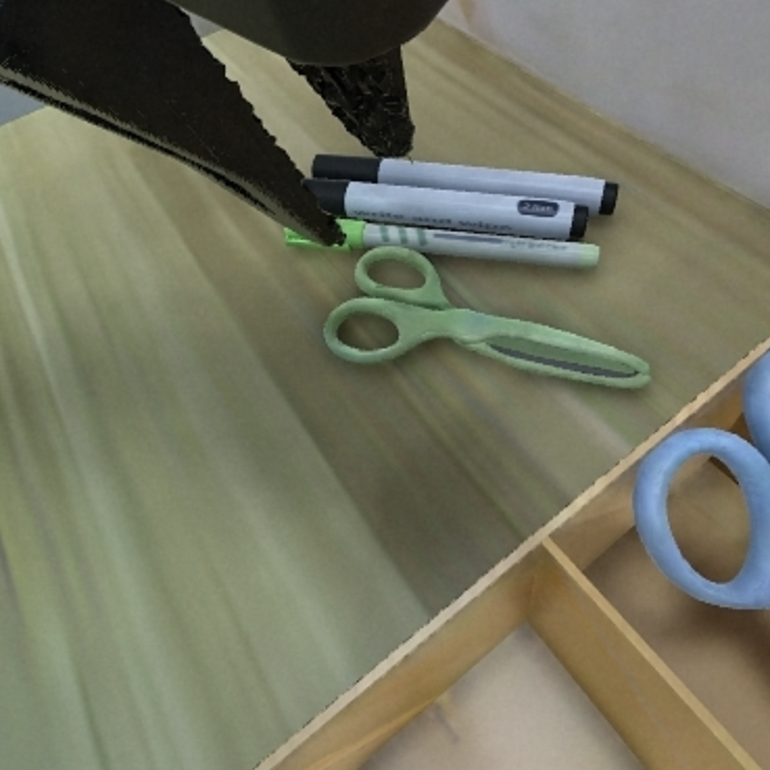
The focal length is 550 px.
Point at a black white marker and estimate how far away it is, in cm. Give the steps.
Pixel: (539, 215)
Opposite edges: (344, 200), (588, 222)
Size in pixels = sqrt((588 - 344)**2 + (222 - 200)**2) = 245 px
True size ~ 11.0 cm
Depth = focal length * true size / size in pixels = 550 * 11.0 / 245 = 24.7 cm
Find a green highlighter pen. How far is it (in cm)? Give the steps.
Pixel: (524, 251)
Opposite edges: (363, 234), (598, 257)
Size in pixels = sqrt((598 - 363)**2 + (257 - 234)**2) = 236 px
True size ~ 10.3 cm
Depth = focal length * true size / size in pixels = 550 * 10.3 / 236 = 24.0 cm
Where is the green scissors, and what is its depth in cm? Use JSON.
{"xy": [618, 368], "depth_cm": 20.4}
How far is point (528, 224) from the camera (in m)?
0.242
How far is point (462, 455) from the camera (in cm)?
20.0
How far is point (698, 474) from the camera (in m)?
0.183
